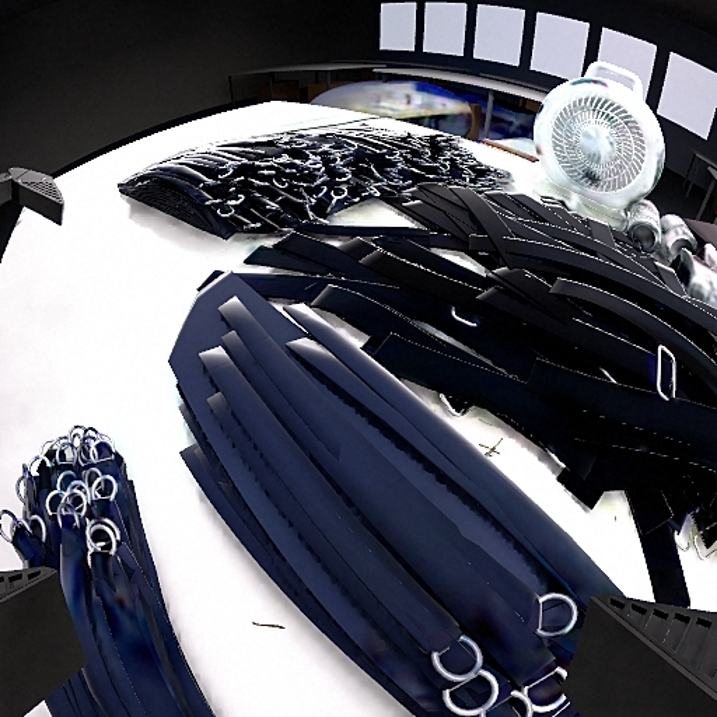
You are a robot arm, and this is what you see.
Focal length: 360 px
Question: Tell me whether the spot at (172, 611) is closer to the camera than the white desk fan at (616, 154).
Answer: Yes.

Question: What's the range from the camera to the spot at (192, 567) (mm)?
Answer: Depth: 186 millimeters.

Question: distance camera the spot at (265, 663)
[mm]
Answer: Looks like 149 millimeters.

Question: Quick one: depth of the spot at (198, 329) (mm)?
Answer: Approximately 279 millimeters.

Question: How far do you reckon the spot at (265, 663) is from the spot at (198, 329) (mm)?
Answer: 253 millimeters

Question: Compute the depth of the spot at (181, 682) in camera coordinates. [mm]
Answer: 120 millimeters or so.

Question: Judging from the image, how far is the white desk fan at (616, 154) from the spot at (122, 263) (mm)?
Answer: ~809 millimeters

